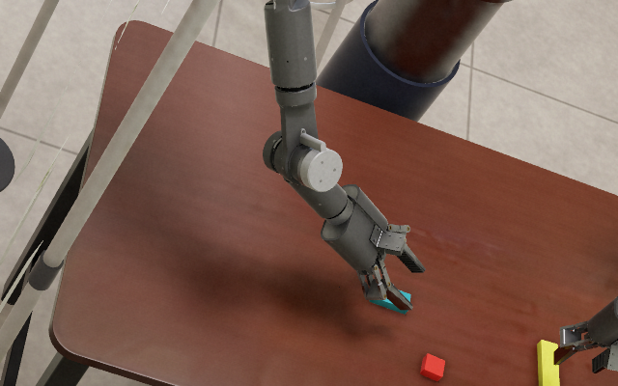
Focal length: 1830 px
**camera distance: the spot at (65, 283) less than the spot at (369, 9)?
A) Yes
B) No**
A

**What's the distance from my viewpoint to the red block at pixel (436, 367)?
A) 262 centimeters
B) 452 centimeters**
A

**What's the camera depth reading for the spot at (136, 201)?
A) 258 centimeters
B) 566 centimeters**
A

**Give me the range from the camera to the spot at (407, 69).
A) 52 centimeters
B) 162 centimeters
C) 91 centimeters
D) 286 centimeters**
D

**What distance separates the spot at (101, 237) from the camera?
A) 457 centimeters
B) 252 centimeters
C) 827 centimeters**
B

